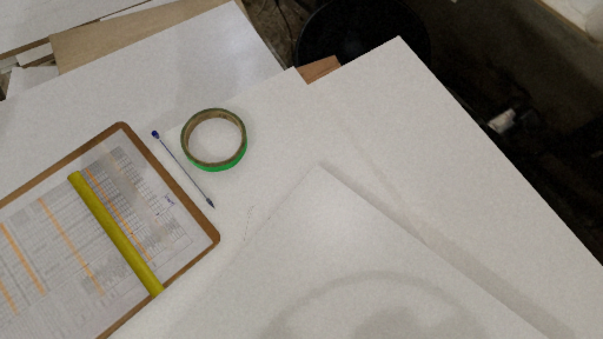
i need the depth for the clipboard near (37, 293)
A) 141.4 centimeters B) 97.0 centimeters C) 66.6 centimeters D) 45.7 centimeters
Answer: D
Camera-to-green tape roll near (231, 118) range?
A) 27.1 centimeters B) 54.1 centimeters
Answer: B
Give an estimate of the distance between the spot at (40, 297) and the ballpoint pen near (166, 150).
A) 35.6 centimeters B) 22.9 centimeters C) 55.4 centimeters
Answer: B
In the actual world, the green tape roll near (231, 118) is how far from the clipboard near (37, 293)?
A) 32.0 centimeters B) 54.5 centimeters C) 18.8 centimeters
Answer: A
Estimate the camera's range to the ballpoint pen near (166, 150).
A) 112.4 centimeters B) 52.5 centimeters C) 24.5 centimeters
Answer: B
